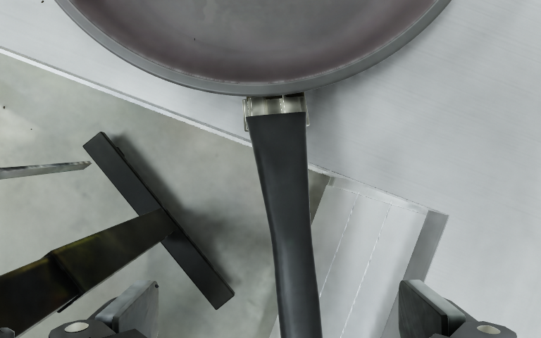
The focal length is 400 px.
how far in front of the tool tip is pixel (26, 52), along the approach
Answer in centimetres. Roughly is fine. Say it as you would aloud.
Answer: fifteen centimetres
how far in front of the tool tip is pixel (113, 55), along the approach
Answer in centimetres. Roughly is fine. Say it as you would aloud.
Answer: fifteen centimetres
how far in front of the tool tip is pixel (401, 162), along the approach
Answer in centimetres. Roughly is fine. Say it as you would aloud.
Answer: fifteen centimetres
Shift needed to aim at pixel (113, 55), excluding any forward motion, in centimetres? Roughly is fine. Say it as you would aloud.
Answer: left: twelve centimetres, up: thirteen centimetres
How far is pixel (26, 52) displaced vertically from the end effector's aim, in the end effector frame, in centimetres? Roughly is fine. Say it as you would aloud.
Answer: up: thirteen centimetres
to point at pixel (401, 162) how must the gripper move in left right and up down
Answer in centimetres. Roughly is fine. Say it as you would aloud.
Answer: right: ten centimetres, up: five centimetres
